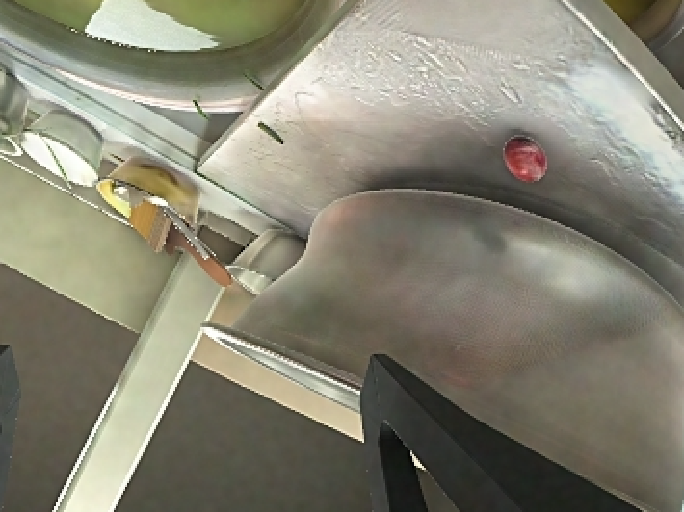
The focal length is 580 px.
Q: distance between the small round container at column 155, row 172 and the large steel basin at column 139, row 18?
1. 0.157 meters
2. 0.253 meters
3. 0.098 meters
2.
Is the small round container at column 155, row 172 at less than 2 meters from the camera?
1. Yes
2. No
1.
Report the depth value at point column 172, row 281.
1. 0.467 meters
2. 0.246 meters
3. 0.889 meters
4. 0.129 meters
3.
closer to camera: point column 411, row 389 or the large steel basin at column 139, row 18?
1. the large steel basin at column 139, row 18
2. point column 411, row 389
2.
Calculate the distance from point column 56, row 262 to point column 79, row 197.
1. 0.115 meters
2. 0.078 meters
1.
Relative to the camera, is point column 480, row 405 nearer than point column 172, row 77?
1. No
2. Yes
2.
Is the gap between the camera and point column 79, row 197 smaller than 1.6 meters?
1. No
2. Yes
2.
